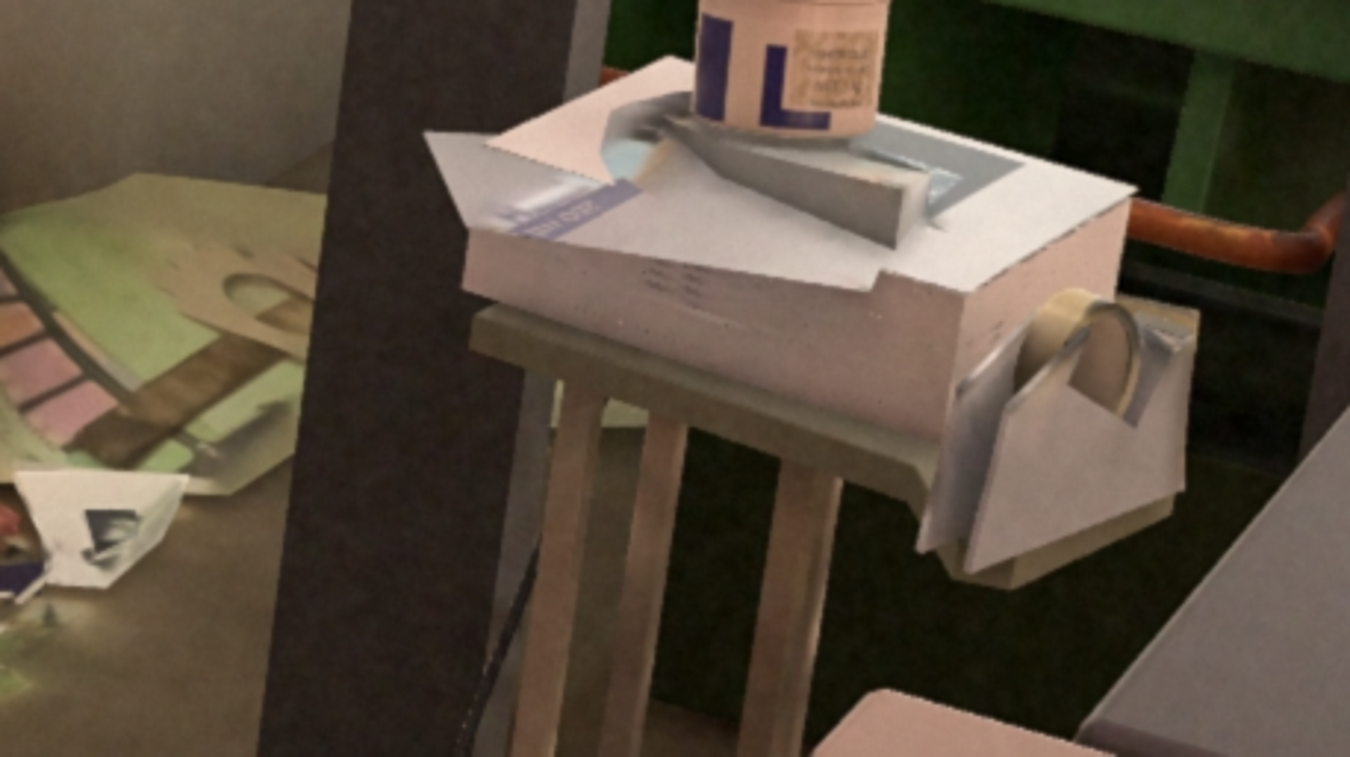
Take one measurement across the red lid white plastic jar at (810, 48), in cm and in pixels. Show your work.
Physical size ≈ 10.6 cm
Endpoints: (695, 37), (880, 55)
Size in the image = sqrt((880 - 695)^2 + (55 - 37)^2) = 186 px
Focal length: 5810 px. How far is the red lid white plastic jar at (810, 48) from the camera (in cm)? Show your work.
Depth = focal length * physical size / size in the image = 5810 * 10.6 / 186 = 331.1 cm
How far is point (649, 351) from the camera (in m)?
3.262
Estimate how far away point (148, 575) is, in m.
4.691
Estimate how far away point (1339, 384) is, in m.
3.533
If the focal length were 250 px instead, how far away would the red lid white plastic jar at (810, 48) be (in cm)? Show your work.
Depth = focal length * physical size / size in the image = 250 * 10.6 / 186 = 14.2 cm
